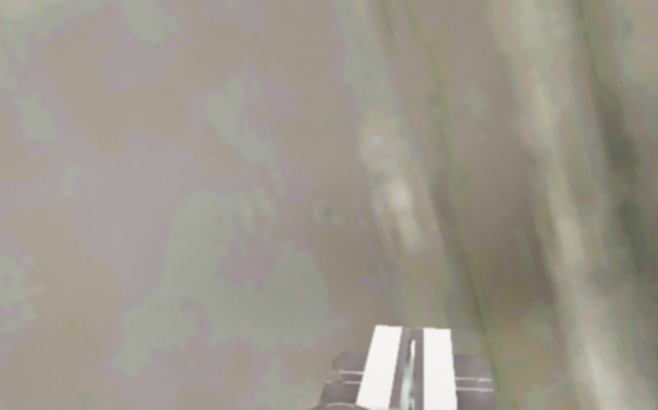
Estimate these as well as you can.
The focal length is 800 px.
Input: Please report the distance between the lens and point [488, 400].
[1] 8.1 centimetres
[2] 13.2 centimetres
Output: [2] 13.2 centimetres
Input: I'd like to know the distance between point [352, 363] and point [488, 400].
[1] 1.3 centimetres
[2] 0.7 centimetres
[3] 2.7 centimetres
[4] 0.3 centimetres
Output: [3] 2.7 centimetres
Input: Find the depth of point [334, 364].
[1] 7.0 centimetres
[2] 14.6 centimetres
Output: [2] 14.6 centimetres
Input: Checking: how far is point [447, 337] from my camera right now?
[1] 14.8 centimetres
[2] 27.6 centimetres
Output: [1] 14.8 centimetres
